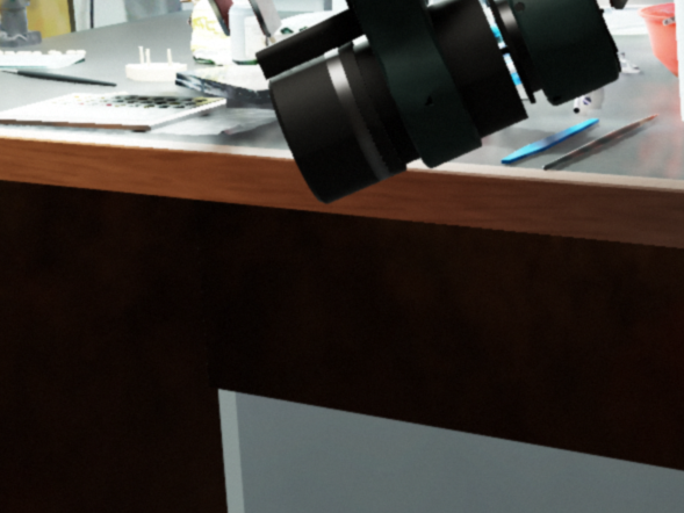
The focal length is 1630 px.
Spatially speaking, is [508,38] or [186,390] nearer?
[508,38]

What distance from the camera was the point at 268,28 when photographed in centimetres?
129.4

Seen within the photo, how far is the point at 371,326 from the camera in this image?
182.4 cm

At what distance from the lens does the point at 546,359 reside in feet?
5.614

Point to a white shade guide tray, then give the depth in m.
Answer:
(35, 59), 1.524 m

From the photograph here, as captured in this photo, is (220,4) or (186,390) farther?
(186,390)

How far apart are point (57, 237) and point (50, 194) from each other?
0.048 m

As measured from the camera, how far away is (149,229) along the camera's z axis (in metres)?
1.856

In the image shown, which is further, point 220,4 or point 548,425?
point 548,425

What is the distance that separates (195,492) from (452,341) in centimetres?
41.3

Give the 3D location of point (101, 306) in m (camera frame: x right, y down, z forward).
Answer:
(-0.266, 0.056, 1.799)

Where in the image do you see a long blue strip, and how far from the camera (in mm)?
(547, 141), 1036 mm

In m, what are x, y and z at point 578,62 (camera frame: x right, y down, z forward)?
(0.095, -0.078, 0.654)

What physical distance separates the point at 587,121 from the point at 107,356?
0.863 meters

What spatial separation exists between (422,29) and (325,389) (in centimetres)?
125.1

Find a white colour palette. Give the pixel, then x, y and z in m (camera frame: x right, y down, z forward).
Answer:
(102, 110), at (-0.178, -0.108, 1.208)

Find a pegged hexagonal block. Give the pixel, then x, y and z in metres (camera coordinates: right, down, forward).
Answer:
(148, 70), at (-0.166, -0.160, 1.394)

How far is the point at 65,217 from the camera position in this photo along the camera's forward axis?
173.6 centimetres

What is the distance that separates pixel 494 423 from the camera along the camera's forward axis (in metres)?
1.767

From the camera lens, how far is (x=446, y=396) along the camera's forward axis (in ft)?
5.880

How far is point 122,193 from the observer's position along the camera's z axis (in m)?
1.811
